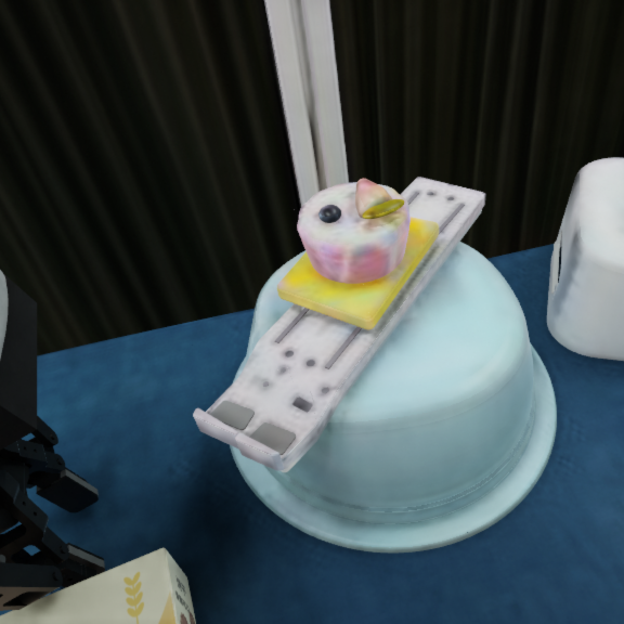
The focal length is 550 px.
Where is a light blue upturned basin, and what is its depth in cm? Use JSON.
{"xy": [467, 387], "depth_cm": 31.8}
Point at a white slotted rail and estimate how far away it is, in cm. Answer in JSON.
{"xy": [328, 362], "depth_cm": 31.9}
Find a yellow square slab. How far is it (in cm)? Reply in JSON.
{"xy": [342, 300], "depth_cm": 33.7}
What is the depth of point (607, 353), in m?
0.437
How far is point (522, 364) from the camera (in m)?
0.340
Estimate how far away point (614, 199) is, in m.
0.434
